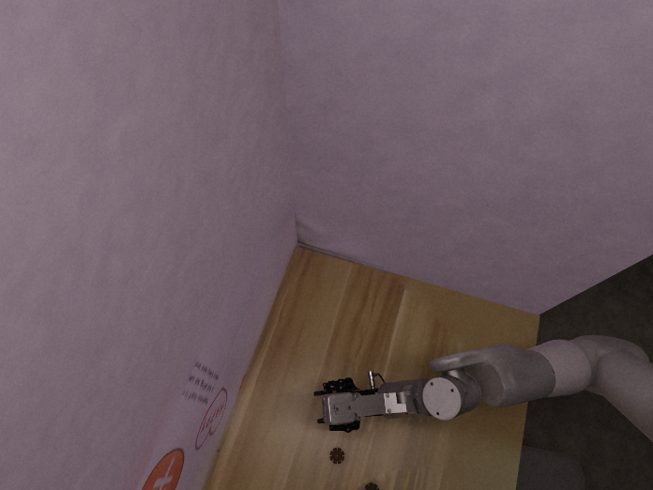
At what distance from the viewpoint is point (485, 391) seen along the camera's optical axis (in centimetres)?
65.7

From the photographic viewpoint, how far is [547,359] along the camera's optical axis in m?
0.679

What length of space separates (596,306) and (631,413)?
1412 millimetres

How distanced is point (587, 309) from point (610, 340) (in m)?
1.209

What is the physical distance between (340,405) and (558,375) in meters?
0.354

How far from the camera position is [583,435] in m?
1.609

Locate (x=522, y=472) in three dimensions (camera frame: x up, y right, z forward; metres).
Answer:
(-0.702, 0.605, 1.300)

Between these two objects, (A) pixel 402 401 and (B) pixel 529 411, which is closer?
(A) pixel 402 401

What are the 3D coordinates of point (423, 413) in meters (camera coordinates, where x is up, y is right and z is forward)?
(-0.256, 0.149, 0.642)

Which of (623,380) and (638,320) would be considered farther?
(638,320)

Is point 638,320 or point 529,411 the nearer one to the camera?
point 529,411

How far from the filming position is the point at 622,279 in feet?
6.118

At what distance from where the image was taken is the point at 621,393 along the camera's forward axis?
0.626 m

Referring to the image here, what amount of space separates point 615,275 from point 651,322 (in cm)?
23.0

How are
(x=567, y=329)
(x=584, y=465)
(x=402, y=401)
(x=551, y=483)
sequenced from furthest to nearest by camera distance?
(x=567, y=329)
(x=584, y=465)
(x=551, y=483)
(x=402, y=401)

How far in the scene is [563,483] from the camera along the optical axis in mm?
1289

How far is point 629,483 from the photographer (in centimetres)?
154.4

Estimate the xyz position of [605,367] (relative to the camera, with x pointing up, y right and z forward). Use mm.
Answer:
(-199, 453, 686)

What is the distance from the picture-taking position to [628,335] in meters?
1.765

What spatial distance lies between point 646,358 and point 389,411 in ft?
1.509

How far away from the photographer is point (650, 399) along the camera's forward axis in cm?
56.7

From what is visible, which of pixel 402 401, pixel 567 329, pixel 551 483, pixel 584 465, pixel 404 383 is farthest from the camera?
pixel 567 329

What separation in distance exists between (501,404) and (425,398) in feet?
0.395
